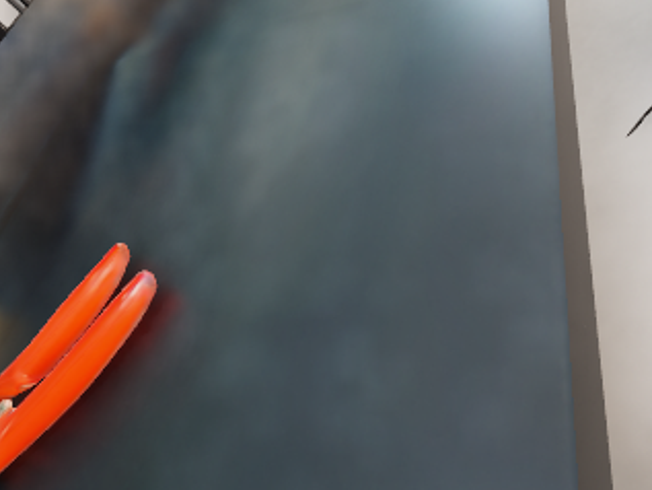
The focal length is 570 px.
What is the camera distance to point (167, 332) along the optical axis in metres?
0.219

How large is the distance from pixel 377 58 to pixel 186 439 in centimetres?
16.9

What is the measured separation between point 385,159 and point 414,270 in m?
0.051

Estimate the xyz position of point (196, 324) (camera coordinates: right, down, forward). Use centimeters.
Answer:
(-4.9, 3.0, 21.2)

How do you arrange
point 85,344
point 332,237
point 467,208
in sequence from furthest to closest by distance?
point 85,344 → point 332,237 → point 467,208

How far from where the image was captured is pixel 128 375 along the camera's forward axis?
0.715 ft

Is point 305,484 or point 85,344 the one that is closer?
point 305,484

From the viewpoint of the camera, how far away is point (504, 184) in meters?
0.170

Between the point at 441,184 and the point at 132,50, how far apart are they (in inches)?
15.06

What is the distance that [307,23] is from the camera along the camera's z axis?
0.303 meters

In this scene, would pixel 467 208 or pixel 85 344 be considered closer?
pixel 467 208

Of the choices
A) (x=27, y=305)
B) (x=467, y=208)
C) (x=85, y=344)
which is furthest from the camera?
(x=27, y=305)

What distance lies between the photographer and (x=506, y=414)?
0.135m

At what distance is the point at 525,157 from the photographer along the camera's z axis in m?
0.171

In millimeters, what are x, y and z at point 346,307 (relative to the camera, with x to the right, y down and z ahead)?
(6, 19, 177)

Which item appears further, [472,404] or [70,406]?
[70,406]

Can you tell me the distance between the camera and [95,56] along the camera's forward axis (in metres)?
0.534

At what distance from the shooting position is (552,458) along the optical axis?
0.125 metres

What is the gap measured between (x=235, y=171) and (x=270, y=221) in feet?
0.157

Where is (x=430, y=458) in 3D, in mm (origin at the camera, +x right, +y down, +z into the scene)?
(24, 49, 138)

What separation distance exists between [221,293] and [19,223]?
25.2 cm

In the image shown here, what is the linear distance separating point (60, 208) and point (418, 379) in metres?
0.292

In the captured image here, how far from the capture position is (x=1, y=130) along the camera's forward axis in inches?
23.41
